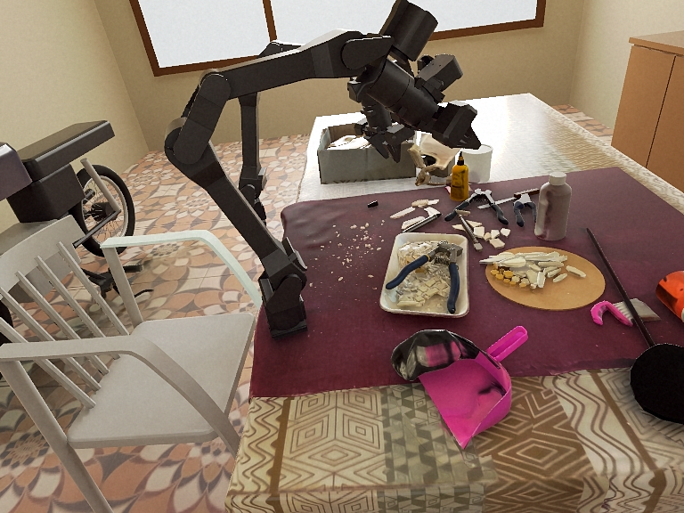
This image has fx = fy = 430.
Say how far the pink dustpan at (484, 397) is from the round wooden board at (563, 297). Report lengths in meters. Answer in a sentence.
The distance separating the pink dustpan at (484, 397) and the round wooden board at (563, 297) is roughly 0.279 metres.
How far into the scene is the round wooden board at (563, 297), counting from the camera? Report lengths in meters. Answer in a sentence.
Measured from the camera, the round wooden board at (563, 297) is 0.767 metres away.
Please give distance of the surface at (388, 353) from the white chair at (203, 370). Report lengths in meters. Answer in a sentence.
Measured point to point, the surface at (388, 353) and the white chair at (203, 370) are 0.733 metres apart.
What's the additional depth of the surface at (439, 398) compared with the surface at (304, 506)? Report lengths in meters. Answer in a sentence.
The surface at (439, 398) is more remote from the camera than the surface at (304, 506) by 0.084 metres.
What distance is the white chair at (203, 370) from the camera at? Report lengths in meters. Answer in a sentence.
The white chair at (203, 370) lies at roughly 1.241 metres from the camera.
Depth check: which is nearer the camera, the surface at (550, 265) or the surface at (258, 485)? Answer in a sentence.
In the depth comparison of the surface at (550, 265) and the surface at (258, 485), the closer one is the surface at (258, 485).
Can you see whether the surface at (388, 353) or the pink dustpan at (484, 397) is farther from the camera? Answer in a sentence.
Of the surface at (388, 353) and the pink dustpan at (484, 397), the more distant from the viewpoint is the surface at (388, 353).
